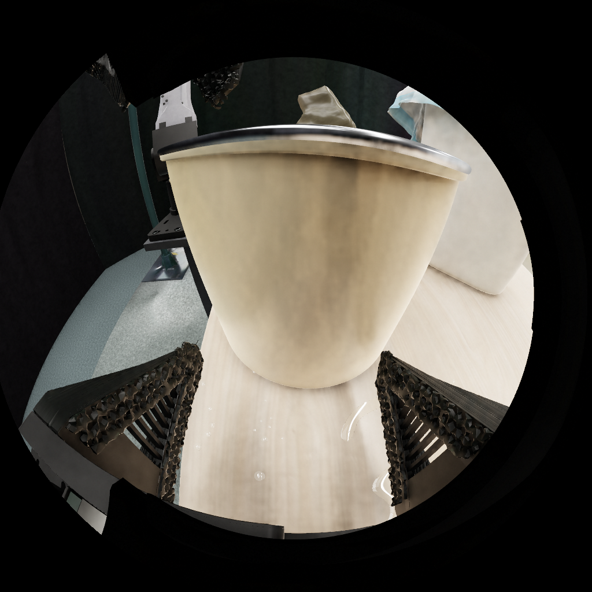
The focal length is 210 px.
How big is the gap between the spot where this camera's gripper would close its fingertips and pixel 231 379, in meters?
0.055

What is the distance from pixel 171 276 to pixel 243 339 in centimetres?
140.8

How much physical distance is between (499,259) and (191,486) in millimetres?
341

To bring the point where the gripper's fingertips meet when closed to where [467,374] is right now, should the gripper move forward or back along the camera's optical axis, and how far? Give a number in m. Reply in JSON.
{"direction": "forward", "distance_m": 0.027}

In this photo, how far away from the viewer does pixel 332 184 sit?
3.7 cm

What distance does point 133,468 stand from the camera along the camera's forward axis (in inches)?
1.50

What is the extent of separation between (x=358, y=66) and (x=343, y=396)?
64.82 inches

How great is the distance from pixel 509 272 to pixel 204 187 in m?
0.308

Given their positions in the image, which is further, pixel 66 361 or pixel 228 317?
pixel 66 361

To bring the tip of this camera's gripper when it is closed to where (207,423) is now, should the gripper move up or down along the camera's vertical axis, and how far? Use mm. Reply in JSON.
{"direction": "down", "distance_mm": 46}

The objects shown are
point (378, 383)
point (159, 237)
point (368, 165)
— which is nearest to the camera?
point (368, 165)

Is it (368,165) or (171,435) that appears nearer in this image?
(368,165)

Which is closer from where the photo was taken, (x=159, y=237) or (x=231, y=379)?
(x=231, y=379)

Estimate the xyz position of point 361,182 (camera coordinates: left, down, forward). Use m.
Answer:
(-0.013, -0.022, 0.036)

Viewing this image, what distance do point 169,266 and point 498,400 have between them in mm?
1639

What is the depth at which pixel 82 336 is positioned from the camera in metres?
0.838

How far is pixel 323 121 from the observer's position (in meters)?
0.066

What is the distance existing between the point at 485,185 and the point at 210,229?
247 mm

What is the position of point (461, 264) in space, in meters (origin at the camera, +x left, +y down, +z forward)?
(-0.198, -0.038, 0.199)

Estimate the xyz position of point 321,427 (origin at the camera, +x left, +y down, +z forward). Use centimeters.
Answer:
(-1.5, 7.8, 10.9)

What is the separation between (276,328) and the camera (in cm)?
8.0

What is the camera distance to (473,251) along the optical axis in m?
0.180

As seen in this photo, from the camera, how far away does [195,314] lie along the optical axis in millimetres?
1021

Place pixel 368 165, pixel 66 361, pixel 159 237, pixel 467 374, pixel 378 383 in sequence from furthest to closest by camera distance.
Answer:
1. pixel 66 361
2. pixel 159 237
3. pixel 467 374
4. pixel 378 383
5. pixel 368 165

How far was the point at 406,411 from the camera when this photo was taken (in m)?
0.073

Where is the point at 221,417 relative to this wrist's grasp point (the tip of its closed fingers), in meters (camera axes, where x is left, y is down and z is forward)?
(0.042, 0.042, 0.011)

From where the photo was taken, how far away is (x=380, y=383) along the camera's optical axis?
0.306 ft
